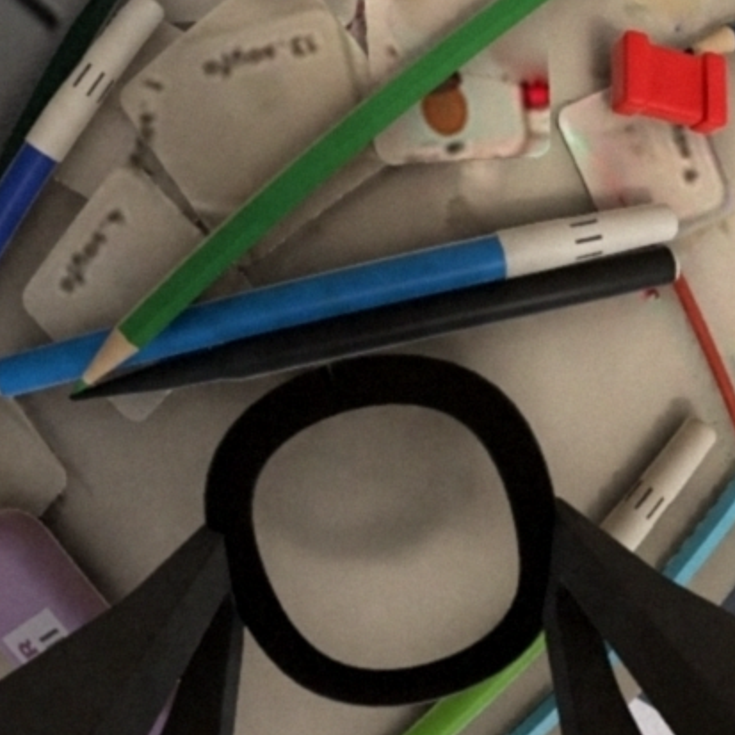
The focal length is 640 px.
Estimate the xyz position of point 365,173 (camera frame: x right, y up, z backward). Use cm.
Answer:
(0.0, 4.0, -12.8)

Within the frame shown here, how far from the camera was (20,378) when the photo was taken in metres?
0.123

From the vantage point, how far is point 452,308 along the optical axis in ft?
0.405

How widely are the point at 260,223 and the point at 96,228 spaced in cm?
3.9

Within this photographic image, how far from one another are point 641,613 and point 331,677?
0.062 meters

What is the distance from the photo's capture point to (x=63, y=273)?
0.128 meters

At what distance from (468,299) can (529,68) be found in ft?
0.179

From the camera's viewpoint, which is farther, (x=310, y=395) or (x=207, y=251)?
(x=207, y=251)

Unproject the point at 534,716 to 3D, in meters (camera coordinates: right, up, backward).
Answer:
(0.042, -0.087, -0.140)

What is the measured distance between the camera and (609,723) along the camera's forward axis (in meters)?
0.083

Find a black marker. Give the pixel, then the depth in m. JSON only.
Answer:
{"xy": [419, 312], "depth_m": 0.124}

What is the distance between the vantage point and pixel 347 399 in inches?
3.45

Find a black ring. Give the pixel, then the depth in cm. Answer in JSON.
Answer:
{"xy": [502, 645], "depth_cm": 10.6}

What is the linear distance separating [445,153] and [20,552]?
4.93 inches

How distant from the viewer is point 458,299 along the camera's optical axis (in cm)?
12.4

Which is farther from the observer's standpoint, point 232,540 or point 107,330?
point 107,330

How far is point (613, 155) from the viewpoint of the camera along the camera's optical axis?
12.9cm

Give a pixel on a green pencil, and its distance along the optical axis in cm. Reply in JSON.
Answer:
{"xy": [241, 221], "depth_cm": 11.6}

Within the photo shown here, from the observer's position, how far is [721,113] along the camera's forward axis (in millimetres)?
117
